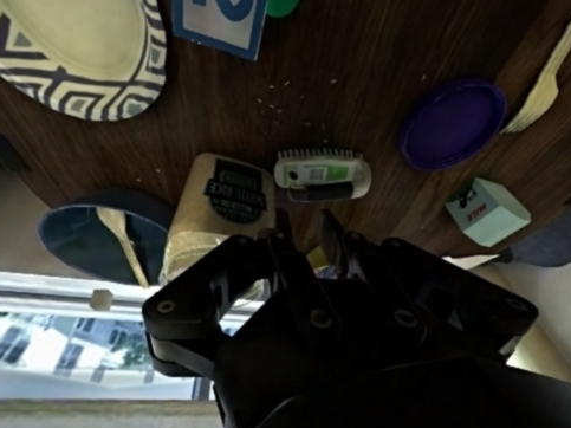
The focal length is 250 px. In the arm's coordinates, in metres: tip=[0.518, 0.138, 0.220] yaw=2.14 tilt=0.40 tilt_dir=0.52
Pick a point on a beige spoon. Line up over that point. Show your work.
Beige spoon: pixel (115, 226)
Going straight down, the gripper lands at: (288, 123)
Gap right in the picture ≈ -0.223 m
Gap up in the picture ≈ -0.142 m
Picture right, in the arm's axes = (cos(yaw), sin(yaw)) = (cos(2.14), sin(2.14)) = (-0.539, 0.842)
Picture up, in the arm's axes = (-sin(yaw), cos(yaw)) = (-0.842, -0.539)
Move = gap right × picture right + gap up × picture up = -0.223 × (-0.539, 0.842) + (-0.142) × (-0.842, -0.539) = (0.240, -0.111) m
Goal = tip + move = (0.518, 0.138) + (0.240, -0.111) = (0.758, 0.027) m
Distance to move = √(0.240² + (-0.111)²) = 0.264 m
Lined up already (within 0.02 m)? 0.264 ≥ 0.02, so no
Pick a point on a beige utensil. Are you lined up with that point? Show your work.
Beige utensil: pixel (529, 115)
Going straight down, the gripper lands at: (288, 123)
Gap right in the picture ≈ 0.237 m
Gap up in the picture ≈ 0.029 m
Picture right, in the arm's axes = (cos(yaw), sin(yaw)) = (cos(2.14), sin(2.14)) = (-0.539, 0.842)
Picture up, in the arm's axes = (-sin(yaw), cos(yaw)) = (-0.842, -0.539)
Move = gap right × picture right + gap up × picture up = 0.237 × (-0.539, 0.842) + 0.029 × (-0.842, -0.539) = (-0.152, 0.184) m
Goal = tip + move = (0.518, 0.138) + (-0.152, 0.184) = (0.366, 0.322) m
Distance to move = √((-0.152)² + 0.184²) = 0.239 m
Lined up (within 0.02 m)? 0.239 ≥ 0.02, so no
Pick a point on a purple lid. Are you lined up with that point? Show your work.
Purple lid: pixel (447, 125)
Going straight down, the gripper lands at: (288, 123)
Gap right in the picture ≈ 0.169 m
Gap up in the picture ≈ 0.008 m
Picture right, in the arm's axes = (cos(yaw), sin(yaw)) = (cos(2.14), sin(2.14)) = (-0.539, 0.842)
Picture up, in the arm's axes = (-sin(yaw), cos(yaw)) = (-0.842, -0.539)
Move = gap right × picture right + gap up × picture up = 0.169 × (-0.539, 0.842) + 0.008 × (-0.842, -0.539) = (-0.098, 0.138) m
Goal = tip + move = (0.518, 0.138) + (-0.098, 0.138) = (0.420, 0.276) m
Distance to move = √((-0.098)² + 0.138²) = 0.169 m
Lined up (within 0.02 m)? 0.169 ≥ 0.02, so no
